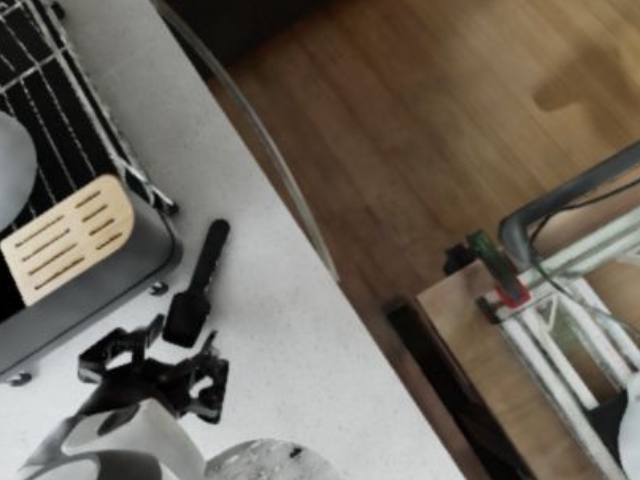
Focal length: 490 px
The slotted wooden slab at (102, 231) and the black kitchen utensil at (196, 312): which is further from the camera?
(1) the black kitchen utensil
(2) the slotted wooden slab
(1)
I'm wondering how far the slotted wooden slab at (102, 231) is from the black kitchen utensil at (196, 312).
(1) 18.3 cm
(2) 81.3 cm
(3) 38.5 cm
(1)
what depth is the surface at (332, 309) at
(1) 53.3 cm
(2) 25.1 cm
(1)
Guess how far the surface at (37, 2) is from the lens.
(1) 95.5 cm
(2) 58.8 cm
(2)
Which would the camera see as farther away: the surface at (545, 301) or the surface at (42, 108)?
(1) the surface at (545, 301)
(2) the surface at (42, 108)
(1)
